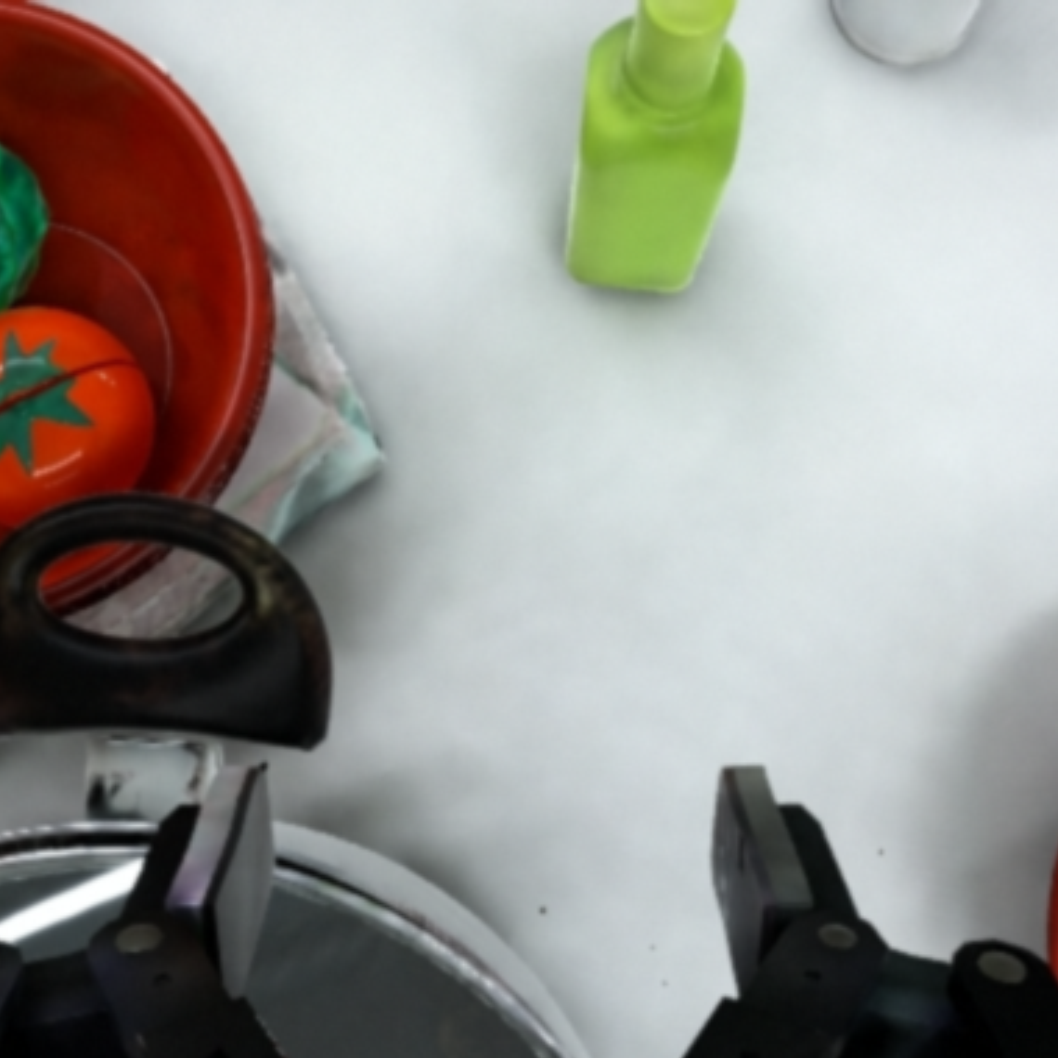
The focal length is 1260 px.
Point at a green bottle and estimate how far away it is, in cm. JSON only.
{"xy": [638, 235], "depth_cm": 34.5}
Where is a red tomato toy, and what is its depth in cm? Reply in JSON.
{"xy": [45, 349], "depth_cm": 32.1}
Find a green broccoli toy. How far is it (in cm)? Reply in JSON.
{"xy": [12, 174], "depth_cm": 33.3}
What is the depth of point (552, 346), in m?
0.38
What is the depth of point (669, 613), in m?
0.38
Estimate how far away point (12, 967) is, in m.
0.15
